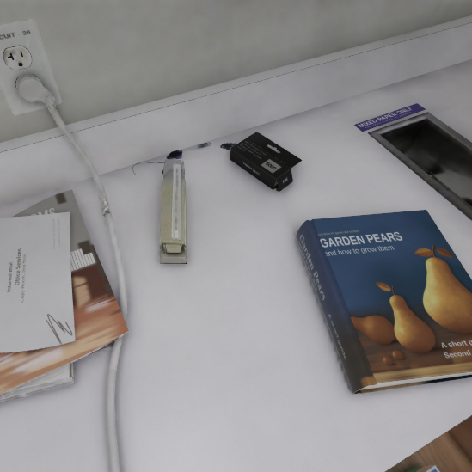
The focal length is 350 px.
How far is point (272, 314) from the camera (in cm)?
49.3
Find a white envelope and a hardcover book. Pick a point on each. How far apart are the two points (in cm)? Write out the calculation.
White envelope: pixel (9, 310), depth ≈ 46.8 cm
Hardcover book: pixel (438, 321), depth ≈ 44.1 cm
Offset in the image plane ≈ 54.9 cm
Depth offset = 46.8 − 44.1 = 2.7 cm
Straight-line distance = √(offset in the image plane² + depth offset²) = √(54.9² + 2.7²) = 55.0 cm
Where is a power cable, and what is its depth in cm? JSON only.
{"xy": [124, 299], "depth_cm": 48.8}
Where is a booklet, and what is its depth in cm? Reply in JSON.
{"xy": [25, 391], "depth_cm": 42.6}
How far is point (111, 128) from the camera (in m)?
0.590
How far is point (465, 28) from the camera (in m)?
0.784
